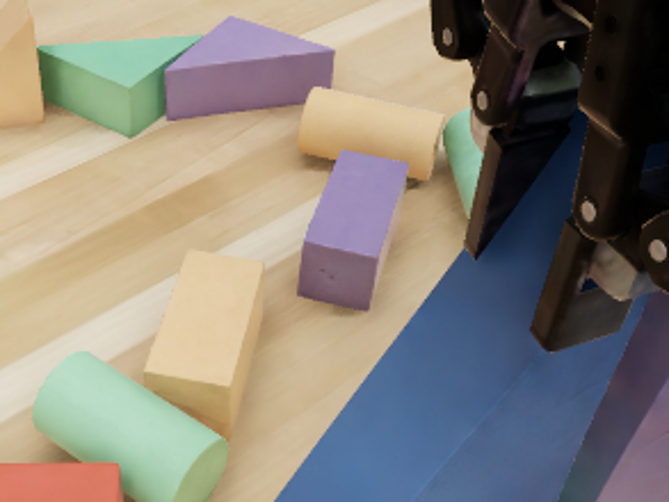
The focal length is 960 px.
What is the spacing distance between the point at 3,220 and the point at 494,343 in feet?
1.13

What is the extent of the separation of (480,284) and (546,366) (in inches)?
1.00

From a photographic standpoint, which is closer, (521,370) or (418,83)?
(521,370)

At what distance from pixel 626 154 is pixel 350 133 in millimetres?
364

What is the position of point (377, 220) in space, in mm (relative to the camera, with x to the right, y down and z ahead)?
(20, -15, 468)

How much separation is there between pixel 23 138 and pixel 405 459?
38.2 cm

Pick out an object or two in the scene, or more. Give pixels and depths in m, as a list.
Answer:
- purple triangle block [220, 76]: 0.564 m
- tan rectangular block [190, 352]: 0.397 m
- purple rectangular block [357, 181]: 0.488 m
- short green cylinder [167, 466]: 0.359 m

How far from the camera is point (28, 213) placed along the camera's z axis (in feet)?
1.65

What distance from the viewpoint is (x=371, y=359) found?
0.45m

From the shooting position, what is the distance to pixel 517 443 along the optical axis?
246 millimetres

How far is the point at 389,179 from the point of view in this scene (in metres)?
0.49

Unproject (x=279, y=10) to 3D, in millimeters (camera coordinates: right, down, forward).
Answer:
(-40, -172, 681)

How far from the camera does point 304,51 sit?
574 mm

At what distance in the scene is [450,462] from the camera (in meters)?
0.24

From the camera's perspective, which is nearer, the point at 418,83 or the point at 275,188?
the point at 275,188

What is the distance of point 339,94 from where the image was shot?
0.54 metres

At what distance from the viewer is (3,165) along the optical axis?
1.741ft
